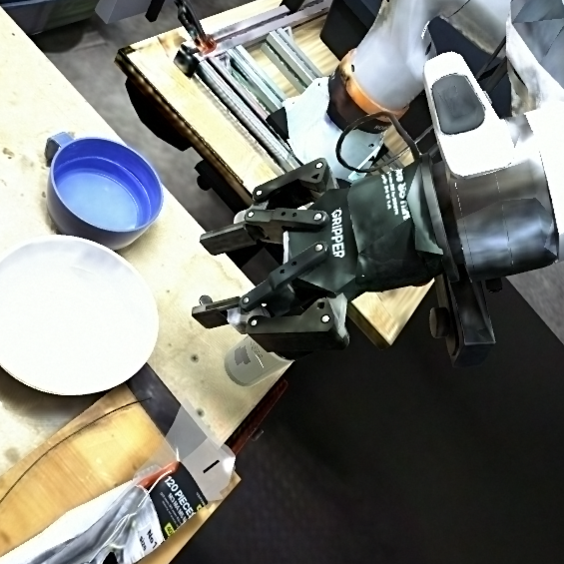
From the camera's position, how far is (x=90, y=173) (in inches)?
22.75

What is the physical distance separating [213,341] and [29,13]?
4.461ft

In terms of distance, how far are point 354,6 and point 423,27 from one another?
15.27 inches

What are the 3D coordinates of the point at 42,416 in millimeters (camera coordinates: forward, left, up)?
(451, 197, -111)

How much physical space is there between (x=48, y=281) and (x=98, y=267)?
0.045m

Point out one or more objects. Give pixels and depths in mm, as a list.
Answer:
- wooden board [122,431]: 461 mm
- translucent container [243,355]: 530 mm
- white bowl [49,312]: 490 mm
- blue bowl [116,211]: 574 mm

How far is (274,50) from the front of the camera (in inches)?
40.70

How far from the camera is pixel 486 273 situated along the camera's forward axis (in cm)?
31.4

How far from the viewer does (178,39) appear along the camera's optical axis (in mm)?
933

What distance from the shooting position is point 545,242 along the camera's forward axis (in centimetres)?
28.9

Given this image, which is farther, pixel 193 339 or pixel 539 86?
pixel 193 339

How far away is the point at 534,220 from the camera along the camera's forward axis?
285 mm

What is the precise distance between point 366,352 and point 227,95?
4.216ft

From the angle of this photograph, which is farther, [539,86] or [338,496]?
[338,496]

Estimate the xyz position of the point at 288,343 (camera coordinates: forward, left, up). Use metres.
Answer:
(0.338, -0.004, -0.038)

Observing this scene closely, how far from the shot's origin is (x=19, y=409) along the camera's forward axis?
0.445 meters

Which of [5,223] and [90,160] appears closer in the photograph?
[5,223]

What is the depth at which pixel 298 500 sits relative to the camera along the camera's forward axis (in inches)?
62.49
